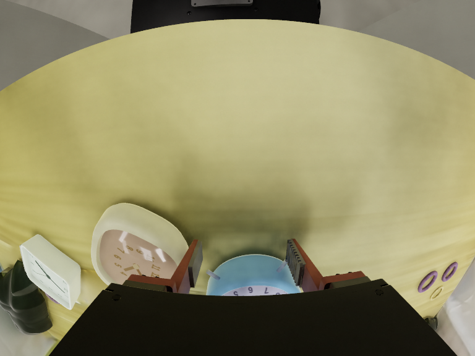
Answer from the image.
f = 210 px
With respect to the gripper tips, the lateral displacement of the purple ring at (x=427, y=277) is 28.1cm right.
The fingertips would come level with the purple ring at (x=427, y=277) after a forward move of 2.1cm.
Depth-wise, along the approach, the surface at (x=70, y=226) lies in front of the fingers by 1.1cm.
Of the two candidates, the surface at (x=419, y=277) and the surface at (x=258, y=254), the one nearest the TCP is the surface at (x=258, y=254).
Measured sideways from the fingers, the position of the surface at (x=70, y=226) is 19.0cm left.
